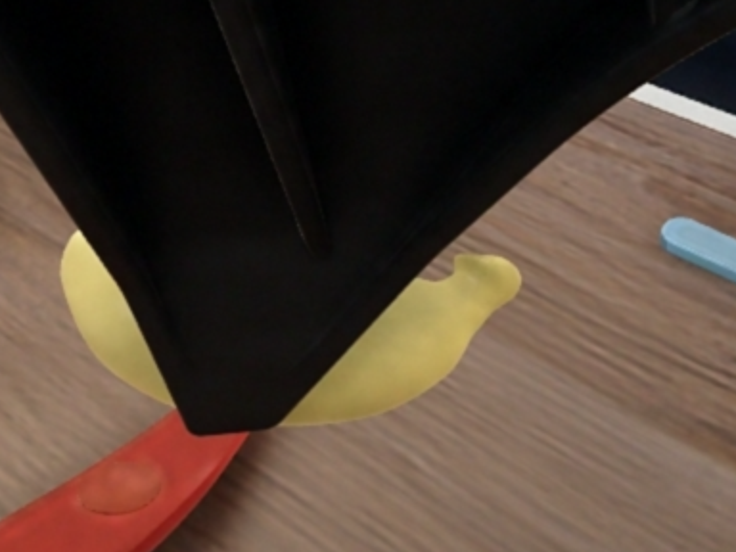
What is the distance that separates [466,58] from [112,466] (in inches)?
5.30

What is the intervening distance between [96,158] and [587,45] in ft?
0.170

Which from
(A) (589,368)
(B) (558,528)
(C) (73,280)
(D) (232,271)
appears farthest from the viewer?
(A) (589,368)

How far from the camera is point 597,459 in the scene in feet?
0.799

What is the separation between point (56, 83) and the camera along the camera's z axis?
0.368 feet

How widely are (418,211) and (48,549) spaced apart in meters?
0.110

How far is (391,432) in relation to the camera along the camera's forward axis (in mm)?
250

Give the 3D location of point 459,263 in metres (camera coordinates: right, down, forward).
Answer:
(0.013, -0.002, 0.169)

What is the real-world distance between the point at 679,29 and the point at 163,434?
0.159 metres

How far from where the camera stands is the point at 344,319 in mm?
137

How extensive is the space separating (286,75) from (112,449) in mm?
149

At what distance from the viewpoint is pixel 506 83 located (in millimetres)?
117

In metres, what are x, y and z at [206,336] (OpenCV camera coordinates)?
(-0.020, 0.007, 0.141)

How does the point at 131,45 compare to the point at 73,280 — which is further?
the point at 73,280

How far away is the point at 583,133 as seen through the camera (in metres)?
0.352

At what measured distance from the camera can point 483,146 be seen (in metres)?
0.121

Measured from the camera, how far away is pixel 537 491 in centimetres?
23.6

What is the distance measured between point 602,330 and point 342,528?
8.7 centimetres

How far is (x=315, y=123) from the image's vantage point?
4.77 inches

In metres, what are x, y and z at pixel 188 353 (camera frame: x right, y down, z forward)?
(-0.022, 0.010, 0.143)

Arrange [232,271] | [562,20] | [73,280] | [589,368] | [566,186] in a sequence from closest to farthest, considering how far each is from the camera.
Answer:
[562,20] < [232,271] < [73,280] < [589,368] < [566,186]

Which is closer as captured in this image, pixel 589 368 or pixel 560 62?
pixel 560 62

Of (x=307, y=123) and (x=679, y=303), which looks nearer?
(x=307, y=123)
